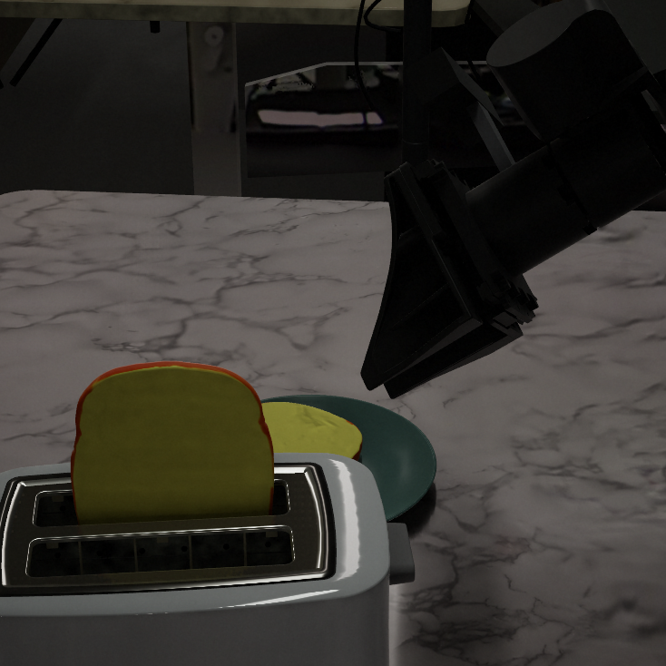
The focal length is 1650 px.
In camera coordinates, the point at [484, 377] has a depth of 130.7 centimeters.
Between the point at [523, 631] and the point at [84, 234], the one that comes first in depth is the point at [523, 631].
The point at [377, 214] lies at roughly 157.7 centimeters from the camera.
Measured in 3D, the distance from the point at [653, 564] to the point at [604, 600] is 5.3 centimeters.
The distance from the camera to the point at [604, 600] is 105.8 centimeters.
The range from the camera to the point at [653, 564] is 109.0 centimeters.
